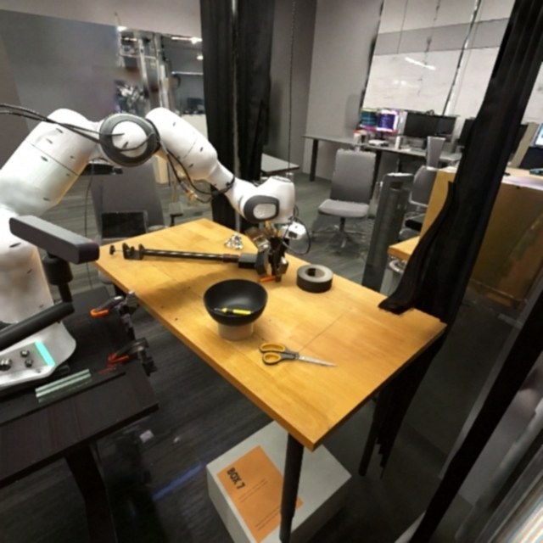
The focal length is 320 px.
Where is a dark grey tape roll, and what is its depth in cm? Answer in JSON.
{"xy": [306, 280], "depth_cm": 107.6}
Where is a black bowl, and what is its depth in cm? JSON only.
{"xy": [221, 293], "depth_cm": 91.8}
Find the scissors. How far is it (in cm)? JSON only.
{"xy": [287, 354], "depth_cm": 82.5}
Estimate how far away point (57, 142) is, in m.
0.65
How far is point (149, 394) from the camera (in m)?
0.79
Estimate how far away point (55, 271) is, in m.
0.50
